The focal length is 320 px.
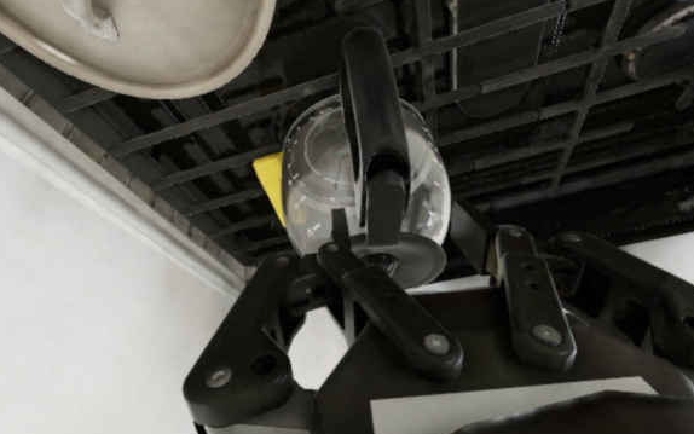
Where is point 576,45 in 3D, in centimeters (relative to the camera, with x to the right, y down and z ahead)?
(23.4, -17.5, 33.4)

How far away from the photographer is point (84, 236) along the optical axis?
36.1 centimetres

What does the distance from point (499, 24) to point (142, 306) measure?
1.612 ft

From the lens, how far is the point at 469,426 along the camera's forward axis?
0.143 feet

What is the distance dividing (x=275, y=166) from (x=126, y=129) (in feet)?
0.51

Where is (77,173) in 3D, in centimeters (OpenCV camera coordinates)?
(-29.2, -4.7, 34.9)

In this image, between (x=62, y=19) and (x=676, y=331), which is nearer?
(x=676, y=331)

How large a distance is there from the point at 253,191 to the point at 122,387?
0.875 ft

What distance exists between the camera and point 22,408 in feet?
0.89

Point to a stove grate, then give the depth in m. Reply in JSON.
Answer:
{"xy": [612, 30], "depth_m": 0.260}

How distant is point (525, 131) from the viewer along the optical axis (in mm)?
415

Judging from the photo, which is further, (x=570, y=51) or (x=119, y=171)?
(x=119, y=171)

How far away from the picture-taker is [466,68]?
0.31m

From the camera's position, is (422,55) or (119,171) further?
(119,171)

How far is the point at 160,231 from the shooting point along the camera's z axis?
44.9cm

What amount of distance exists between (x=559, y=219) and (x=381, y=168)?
371 millimetres

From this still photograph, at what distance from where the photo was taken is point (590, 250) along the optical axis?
11.0 cm

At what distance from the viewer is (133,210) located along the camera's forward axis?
16.20 inches
